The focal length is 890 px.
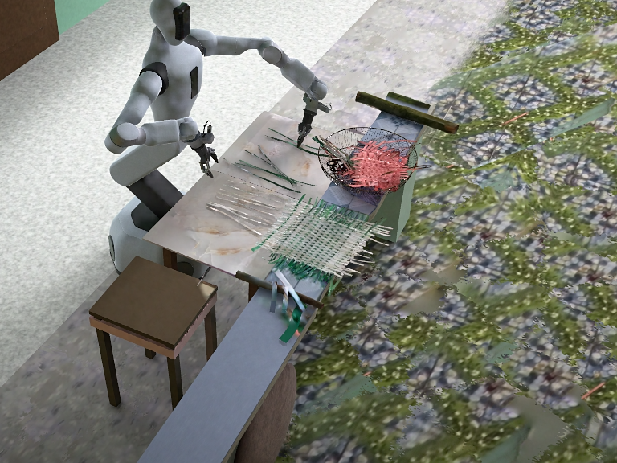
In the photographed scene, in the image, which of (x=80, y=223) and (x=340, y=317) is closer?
(x=340, y=317)

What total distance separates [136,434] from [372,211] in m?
1.429

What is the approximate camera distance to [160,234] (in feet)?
12.958

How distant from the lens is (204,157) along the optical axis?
3972 millimetres

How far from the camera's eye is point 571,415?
4067 millimetres

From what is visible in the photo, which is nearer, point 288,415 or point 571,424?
point 288,415

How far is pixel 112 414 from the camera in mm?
4016

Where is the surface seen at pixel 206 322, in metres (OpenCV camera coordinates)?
(-0.445, 0.396, 3.887)

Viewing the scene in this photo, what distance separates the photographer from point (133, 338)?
11.856ft

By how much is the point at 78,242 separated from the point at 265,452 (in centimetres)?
184.5

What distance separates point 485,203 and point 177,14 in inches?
88.86

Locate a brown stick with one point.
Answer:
[267, 284]

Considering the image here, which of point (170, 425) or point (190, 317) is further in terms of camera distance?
point (190, 317)

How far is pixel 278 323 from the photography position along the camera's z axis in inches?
135.92

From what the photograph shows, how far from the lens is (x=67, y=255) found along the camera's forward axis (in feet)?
15.671

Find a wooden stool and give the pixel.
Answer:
(165, 299)

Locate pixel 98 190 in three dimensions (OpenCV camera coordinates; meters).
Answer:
(-1.217, -0.235, 5.181)

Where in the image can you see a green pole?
(380, 104)

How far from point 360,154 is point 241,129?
162.9cm

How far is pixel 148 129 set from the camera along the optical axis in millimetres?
3671
